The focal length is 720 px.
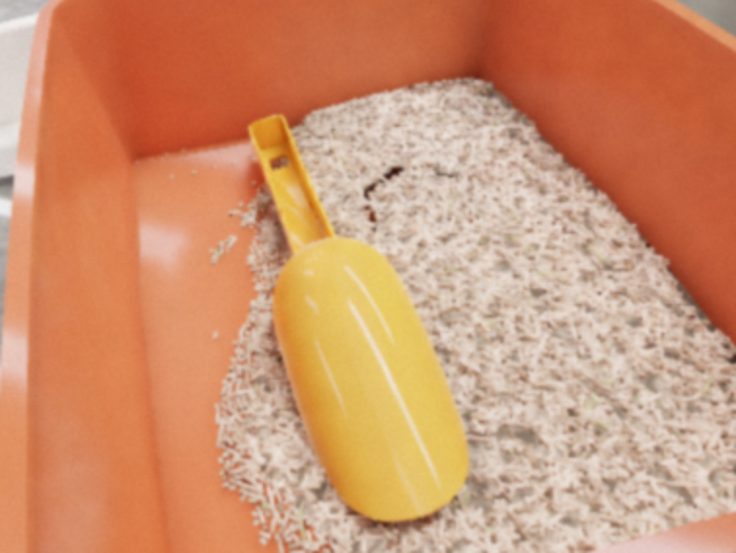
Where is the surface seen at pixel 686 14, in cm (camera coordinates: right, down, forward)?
(12.8, -10.7, 30.7)

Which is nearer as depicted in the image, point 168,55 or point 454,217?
point 454,217

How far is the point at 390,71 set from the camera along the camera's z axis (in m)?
0.44

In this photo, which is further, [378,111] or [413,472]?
[378,111]

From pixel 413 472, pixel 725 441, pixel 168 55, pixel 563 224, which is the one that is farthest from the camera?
pixel 168 55

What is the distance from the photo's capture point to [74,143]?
305 millimetres

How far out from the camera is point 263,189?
1.303ft

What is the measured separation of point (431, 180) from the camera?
38.2 cm

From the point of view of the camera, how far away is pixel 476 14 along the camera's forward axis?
0.43 metres

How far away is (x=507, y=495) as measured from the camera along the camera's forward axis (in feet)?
0.87

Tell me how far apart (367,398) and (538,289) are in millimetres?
101

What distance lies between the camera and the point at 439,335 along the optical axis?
0.31 m

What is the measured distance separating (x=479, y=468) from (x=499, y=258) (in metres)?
0.10

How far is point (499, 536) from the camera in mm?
256

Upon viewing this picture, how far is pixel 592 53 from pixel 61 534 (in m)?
0.31

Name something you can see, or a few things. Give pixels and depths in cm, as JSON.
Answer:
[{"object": "yellow litter scoop", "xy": [322, 316], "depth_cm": 27.4}]

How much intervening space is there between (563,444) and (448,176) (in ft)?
0.52

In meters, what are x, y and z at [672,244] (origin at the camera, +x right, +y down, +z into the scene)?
(0.128, -0.015, 0.329)
